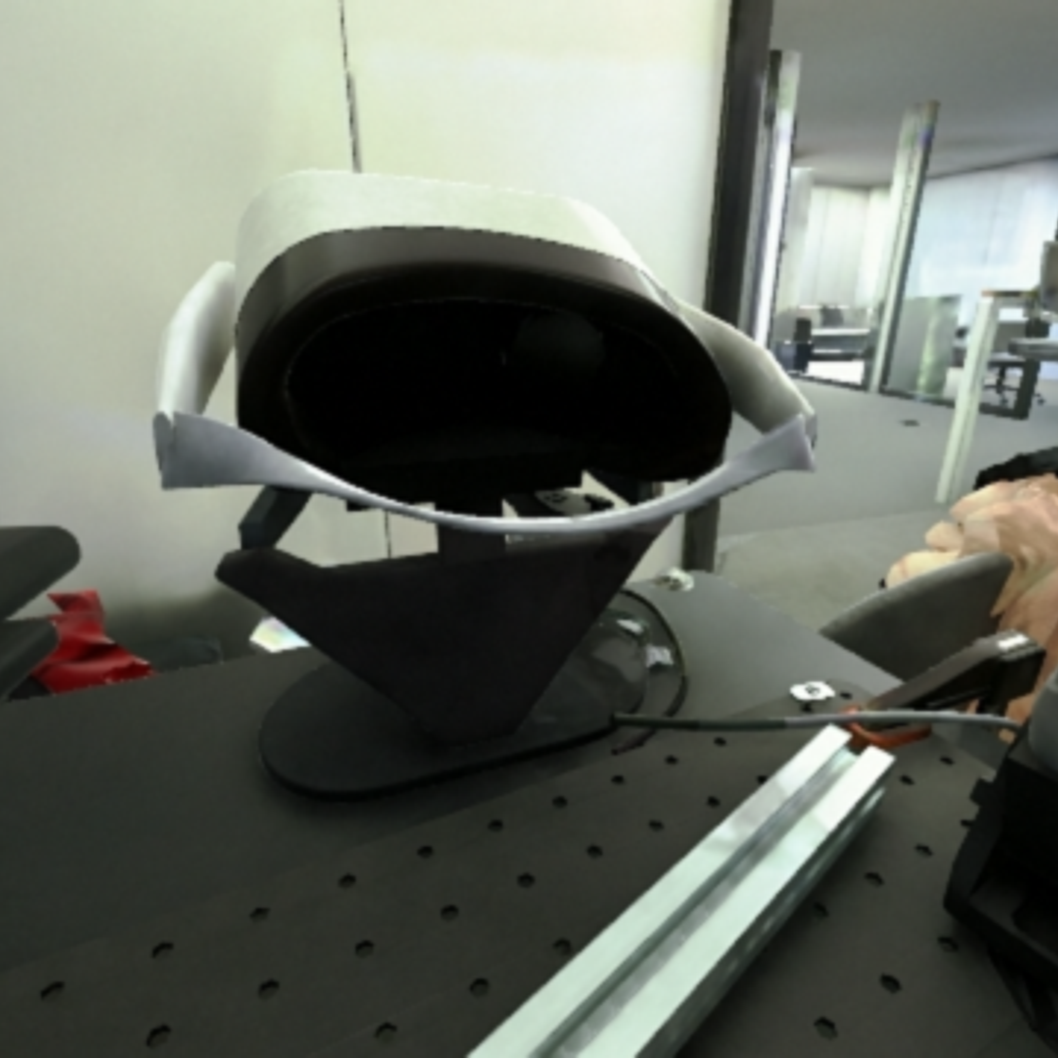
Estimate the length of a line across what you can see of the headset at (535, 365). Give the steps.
Physical size ≈ 19.3 cm
Opposite edges: (172, 317), (804, 402)
Size in the image = √((804 − 172)² + (402 − 317)²) = 638 px
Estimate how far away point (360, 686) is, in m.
0.318
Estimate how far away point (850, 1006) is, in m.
0.176
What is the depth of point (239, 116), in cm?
142.6
